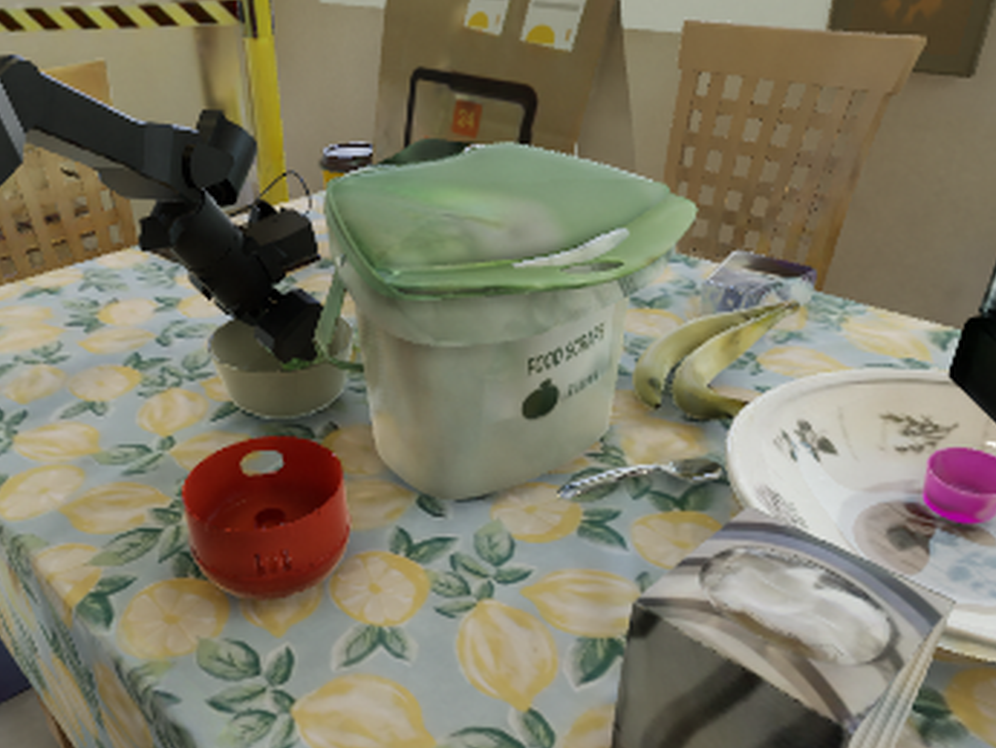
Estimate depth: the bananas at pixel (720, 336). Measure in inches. 33.6 inches
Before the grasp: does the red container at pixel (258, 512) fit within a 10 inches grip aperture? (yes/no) yes
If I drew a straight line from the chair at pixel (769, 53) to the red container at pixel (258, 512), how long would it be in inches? 54.3 inches
